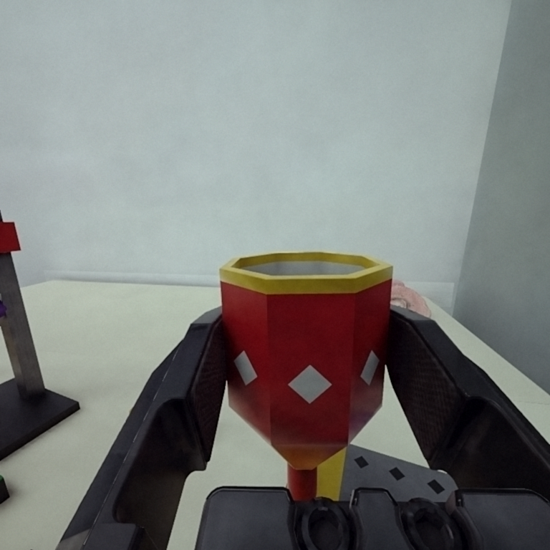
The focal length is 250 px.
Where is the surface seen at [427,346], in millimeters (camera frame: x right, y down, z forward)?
(39, 18, 65)

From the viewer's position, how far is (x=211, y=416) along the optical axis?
0.068 m

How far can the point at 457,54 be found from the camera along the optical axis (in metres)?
0.549

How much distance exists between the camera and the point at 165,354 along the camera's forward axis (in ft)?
1.307

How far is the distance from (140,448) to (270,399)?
1.37 inches

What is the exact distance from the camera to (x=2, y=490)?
192 millimetres

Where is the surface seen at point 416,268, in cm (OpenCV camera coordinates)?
(37.0, -1.8, 66.3)

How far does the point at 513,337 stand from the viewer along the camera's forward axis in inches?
18.24

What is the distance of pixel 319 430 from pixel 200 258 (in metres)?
0.744

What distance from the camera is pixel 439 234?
25.00 inches

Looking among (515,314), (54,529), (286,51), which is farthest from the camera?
(286,51)

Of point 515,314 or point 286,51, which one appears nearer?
point 515,314

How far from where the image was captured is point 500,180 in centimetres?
51.9

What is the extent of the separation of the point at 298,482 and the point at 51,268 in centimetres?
111.3

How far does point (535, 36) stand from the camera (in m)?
0.450

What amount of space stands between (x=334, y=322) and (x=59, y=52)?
109.3cm

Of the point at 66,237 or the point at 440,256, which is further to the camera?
the point at 66,237
